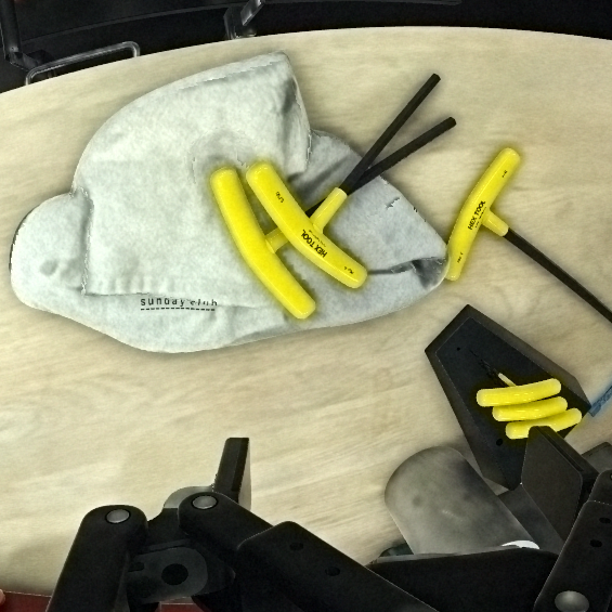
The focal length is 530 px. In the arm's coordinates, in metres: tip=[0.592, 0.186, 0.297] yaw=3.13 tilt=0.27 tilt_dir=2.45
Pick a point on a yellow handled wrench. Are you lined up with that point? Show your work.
Yellow handled wrench: pixel (275, 189)
Where the gripper would land: (258, 266)
Error right in the picture ≈ 0.011 m
Error up in the picture ≈ 0.057 m
Picture right, in the arm's axes = (cos(yaw), sin(yaw)) = (cos(3.13), sin(3.13)) = (-1.000, 0.012)
Picture up, in the arm's axes = (-sin(yaw), cos(yaw)) = (-0.012, -1.000)
Move = error right × picture right + error up × picture up = 0.011 × (-1.000, 0.012) + 0.057 × (-0.012, -1.000) = (-0.012, -0.057) m
New position = tip + move = (0.592, 0.186) + (-0.012, -0.057) = (0.580, 0.129) m
Distance to move = √((-0.012)² + (-0.057)²) = 0.058 m
Lined up (within 0.02 m)? 0.058 ≥ 0.02, so no
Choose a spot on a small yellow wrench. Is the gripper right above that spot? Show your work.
Small yellow wrench: pixel (552, 421)
Where the gripper would land: (258, 266)
Error right in the picture ≈ 0.219 m
Error up in the picture ≈ -0.120 m
Picture right, in the arm's axes = (cos(yaw), sin(yaw)) = (cos(3.13), sin(3.13)) = (-1.000, 0.012)
Picture up, in the arm's axes = (-sin(yaw), cos(yaw)) = (-0.012, -1.000)
Move = error right × picture right + error up × picture up = 0.219 × (-1.000, 0.012) + (-0.120) × (-0.012, -1.000) = (-0.218, 0.123) m
New position = tip + move = (0.592, 0.186) + (-0.218, 0.123) = (0.374, 0.309) m
Distance to move = √((-0.218)² + 0.123²) = 0.250 m
Lined up (within 0.02 m)? 0.250 ≥ 0.02, so no
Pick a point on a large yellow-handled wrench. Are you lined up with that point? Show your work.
Large yellow-handled wrench: pixel (466, 221)
Where the gripper would land: (258, 266)
Error right in the picture ≈ 0.183 m
Error up in the picture ≈ 0.019 m
Picture right, in the arm's axes = (cos(yaw), sin(yaw)) = (cos(3.13), sin(3.13)) = (-1.000, 0.012)
Picture up, in the arm's axes = (-sin(yaw), cos(yaw)) = (-0.012, -1.000)
Move = error right × picture right + error up × picture up = 0.183 × (-1.000, 0.012) + 0.019 × (-0.012, -1.000) = (-0.183, -0.017) m
New position = tip + move = (0.592, 0.186) + (-0.183, -0.017) = (0.409, 0.169) m
Distance to move = √((-0.183)² + (-0.017)²) = 0.184 m
Lined up (within 0.02 m)? 0.184 ≥ 0.02, so no
